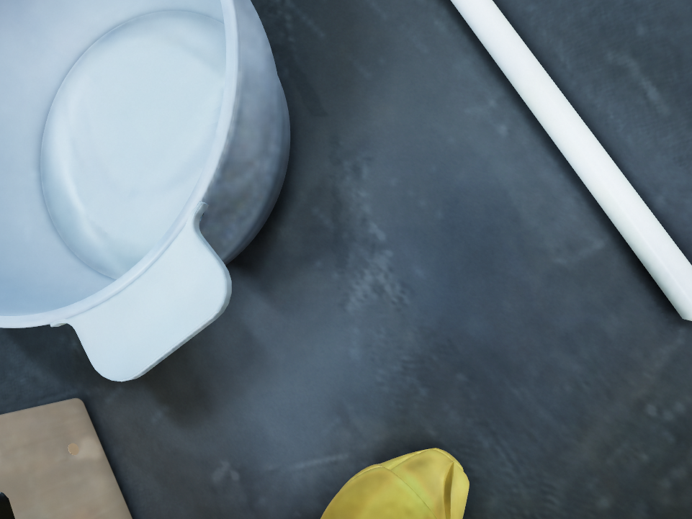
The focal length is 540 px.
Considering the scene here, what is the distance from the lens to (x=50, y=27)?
0.600 ft

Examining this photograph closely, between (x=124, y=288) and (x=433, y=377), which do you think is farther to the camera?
(x=433, y=377)

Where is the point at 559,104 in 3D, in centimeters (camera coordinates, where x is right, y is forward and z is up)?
(5.6, 14.3, 4.1)

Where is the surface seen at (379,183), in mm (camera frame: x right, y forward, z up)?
(10, 164, 23)

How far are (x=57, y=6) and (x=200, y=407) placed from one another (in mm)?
142

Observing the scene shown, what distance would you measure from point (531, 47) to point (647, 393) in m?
0.10

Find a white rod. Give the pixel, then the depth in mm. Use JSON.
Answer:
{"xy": [482, 11], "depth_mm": 150}

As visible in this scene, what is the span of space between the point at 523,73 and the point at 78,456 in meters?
0.18

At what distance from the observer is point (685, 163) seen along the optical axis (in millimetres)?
142

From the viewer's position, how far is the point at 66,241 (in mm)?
190

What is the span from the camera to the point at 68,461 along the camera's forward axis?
0.17m

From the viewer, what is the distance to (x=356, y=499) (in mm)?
130

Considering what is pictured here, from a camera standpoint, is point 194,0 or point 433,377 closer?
point 433,377

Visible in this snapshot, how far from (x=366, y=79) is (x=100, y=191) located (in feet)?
0.33

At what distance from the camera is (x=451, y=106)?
0.524 ft

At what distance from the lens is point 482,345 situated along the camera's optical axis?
15.1 cm

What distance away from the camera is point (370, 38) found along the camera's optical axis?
16.8 cm
